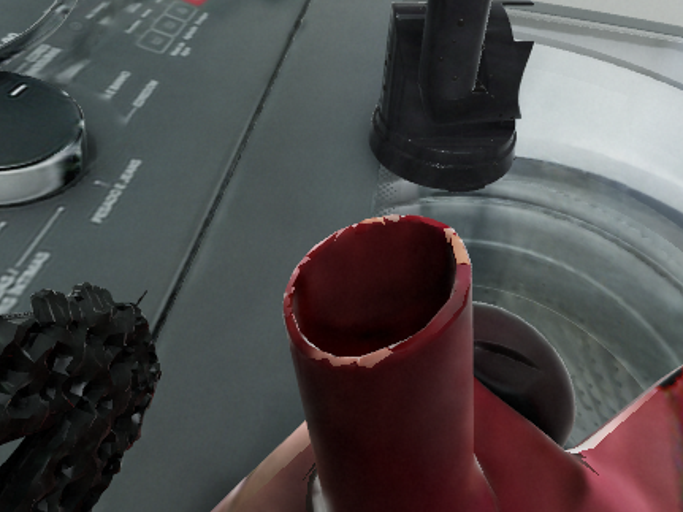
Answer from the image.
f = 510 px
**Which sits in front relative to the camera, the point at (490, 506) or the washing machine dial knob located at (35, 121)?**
In the comparison between the point at (490, 506) and the washing machine dial knob located at (35, 121), the closer to the camera is the point at (490, 506).

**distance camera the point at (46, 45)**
The image puts the point at (46, 45) at a depth of 301 millimeters.

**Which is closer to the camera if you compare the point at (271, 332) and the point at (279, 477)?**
Checking the point at (271, 332) against the point at (279, 477), the one with less depth is the point at (279, 477).

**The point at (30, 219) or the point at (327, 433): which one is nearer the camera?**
Measured from the camera, the closer of the point at (30, 219) and the point at (327, 433) is the point at (327, 433).

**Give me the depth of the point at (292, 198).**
The estimated depth of the point at (292, 198) from the camera is 263 millimeters.

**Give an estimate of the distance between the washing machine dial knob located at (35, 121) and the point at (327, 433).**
The vector from the washing machine dial knob located at (35, 121) to the point at (327, 433) has a length of 226 millimeters.

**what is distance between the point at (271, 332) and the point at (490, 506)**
Measured in 3D, the distance from the point at (271, 332) to the point at (490, 506) is 124 millimeters.

